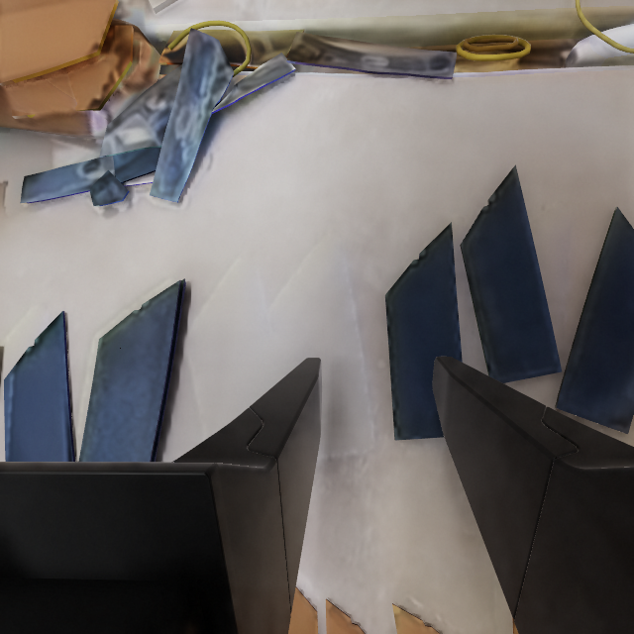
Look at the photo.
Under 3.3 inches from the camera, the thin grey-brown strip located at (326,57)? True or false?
false
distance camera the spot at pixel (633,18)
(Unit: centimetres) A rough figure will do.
13 centimetres
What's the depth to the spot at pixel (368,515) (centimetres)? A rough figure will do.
12 centimetres
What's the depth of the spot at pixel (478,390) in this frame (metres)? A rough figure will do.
0.08 metres
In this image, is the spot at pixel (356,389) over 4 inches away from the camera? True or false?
true
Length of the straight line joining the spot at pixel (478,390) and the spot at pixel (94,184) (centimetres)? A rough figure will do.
14 centimetres
